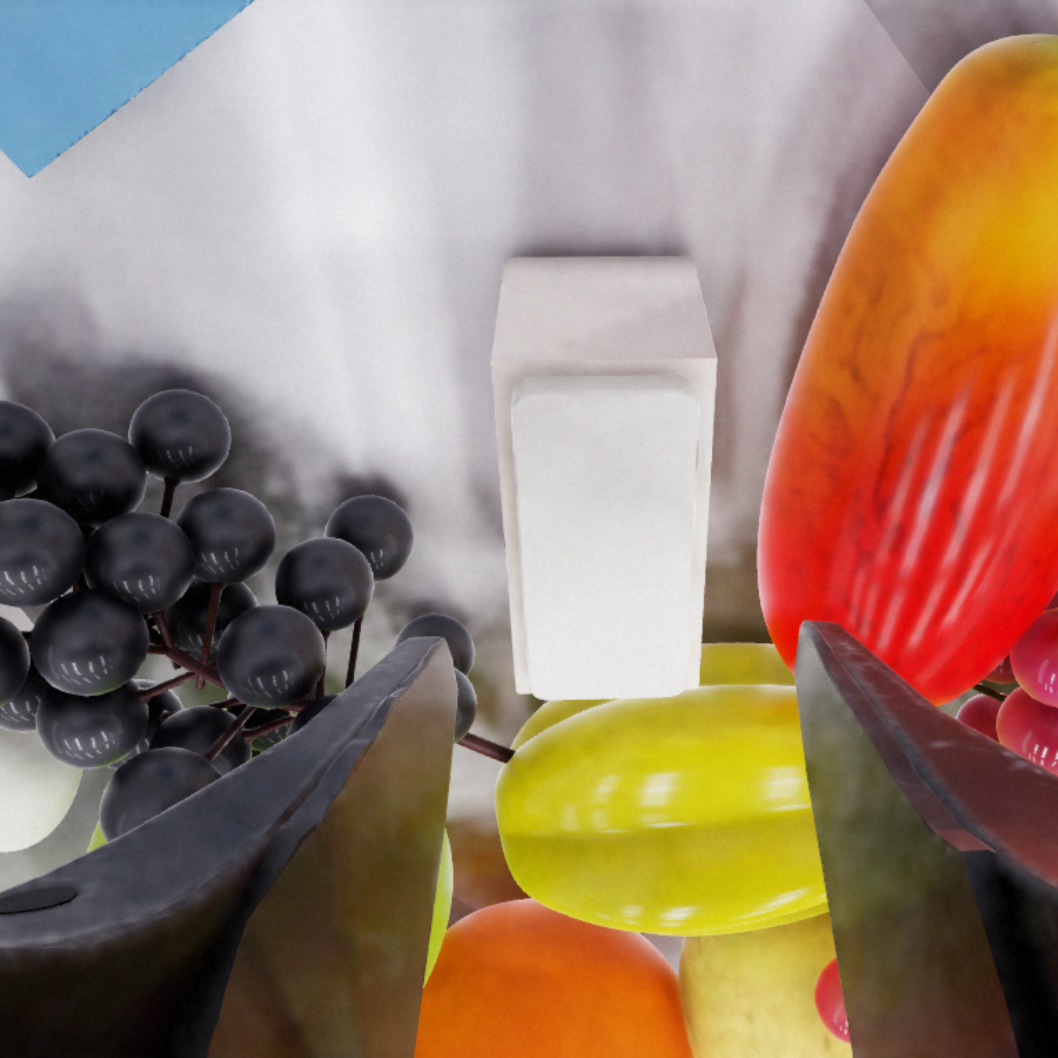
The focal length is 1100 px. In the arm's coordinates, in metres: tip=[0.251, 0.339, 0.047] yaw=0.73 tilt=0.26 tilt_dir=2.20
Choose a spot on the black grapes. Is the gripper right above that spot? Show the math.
Black grapes: pixel (2, 515)
Where the gripper would land: (614, 508)
Error right in the picture ≈ -0.089 m
Error up in the picture ≈ 0.003 m
Picture right, in the arm's axes = (cos(yaw), sin(yaw)) = (cos(0.73), sin(0.73)) = (0.745, 0.667)
Picture up, in the arm's axes = (-sin(yaw), cos(yaw)) = (-0.667, 0.745)
Move = error right * picture right + error up * picture up = -0.089 * (0.745, 0.667) + 0.003 * (-0.667, 0.745) = (-0.068, -0.057) m
Goal = tip + move = (0.251, 0.339) + (-0.068, -0.057) = (0.183, 0.282) m
Length of the move = sqrt((-0.068)^2 + (-0.057)^2) = 0.089 m
Lined up (within 0.02 m)? 0.089 >= 0.02, so no
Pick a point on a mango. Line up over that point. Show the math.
Mango: pixel (984, 239)
Where the gripper would land: (614, 508)
Error right in the picture ≈ 0.049 m
Error up in the picture ≈ 0.038 m
Picture right, in the arm's axes = (cos(yaw), sin(yaw)) = (cos(0.73), sin(0.73)) = (0.745, 0.667)
Picture up, in the arm's axes = (-sin(yaw), cos(yaw)) = (-0.667, 0.745)
Move = error right * picture right + error up * picture up = 0.049 * (0.745, 0.667) + 0.038 * (-0.667, 0.745) = (0.011, 0.061) m
Goal = tip + move = (0.251, 0.339) + (0.011, 0.061) = (0.262, 0.400) m
Length of the move = sqrt(0.011^2 + 0.061^2) = 0.062 m
Lined up before the move (within 0.02 m)? 0.062 >= 0.02, so no
